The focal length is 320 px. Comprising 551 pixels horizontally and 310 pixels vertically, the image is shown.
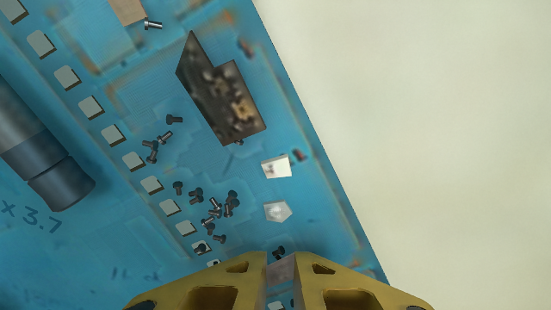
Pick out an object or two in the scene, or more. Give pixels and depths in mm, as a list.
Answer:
- small black circuit board [217, 86]: 76 mm

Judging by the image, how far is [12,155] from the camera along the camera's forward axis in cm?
7.4

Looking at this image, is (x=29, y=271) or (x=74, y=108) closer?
(x=74, y=108)

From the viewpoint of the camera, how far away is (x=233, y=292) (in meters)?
0.070

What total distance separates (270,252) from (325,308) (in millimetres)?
41

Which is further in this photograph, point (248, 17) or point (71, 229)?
point (71, 229)

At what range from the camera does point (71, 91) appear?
3.13 inches

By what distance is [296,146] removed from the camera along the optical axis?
0.085 m

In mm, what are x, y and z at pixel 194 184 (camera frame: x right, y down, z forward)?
(-23, 8, 91)

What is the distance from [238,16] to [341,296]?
66mm

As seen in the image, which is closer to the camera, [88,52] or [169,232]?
[88,52]

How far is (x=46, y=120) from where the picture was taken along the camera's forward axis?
0.273 feet

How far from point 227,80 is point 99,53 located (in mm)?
31

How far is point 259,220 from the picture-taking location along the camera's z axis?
9.6 cm

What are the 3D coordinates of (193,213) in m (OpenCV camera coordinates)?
(-0.025, 0.018, 0.095)

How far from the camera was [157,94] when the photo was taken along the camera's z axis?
7.9 centimetres

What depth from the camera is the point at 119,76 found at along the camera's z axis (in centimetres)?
7.7
